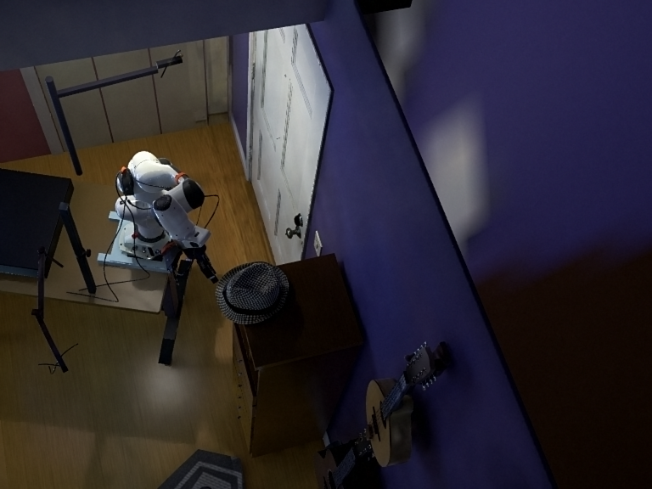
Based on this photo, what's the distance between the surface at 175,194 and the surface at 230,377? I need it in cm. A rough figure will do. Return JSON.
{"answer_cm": 188}

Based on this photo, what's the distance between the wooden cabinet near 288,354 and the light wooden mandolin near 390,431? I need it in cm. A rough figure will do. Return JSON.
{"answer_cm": 60}

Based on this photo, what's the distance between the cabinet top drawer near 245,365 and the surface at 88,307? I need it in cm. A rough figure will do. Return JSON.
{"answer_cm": 156}

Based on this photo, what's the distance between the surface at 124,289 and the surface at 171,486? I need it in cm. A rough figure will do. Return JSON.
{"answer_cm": 111}

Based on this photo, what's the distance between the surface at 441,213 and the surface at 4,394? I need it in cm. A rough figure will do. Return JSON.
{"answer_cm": 306}

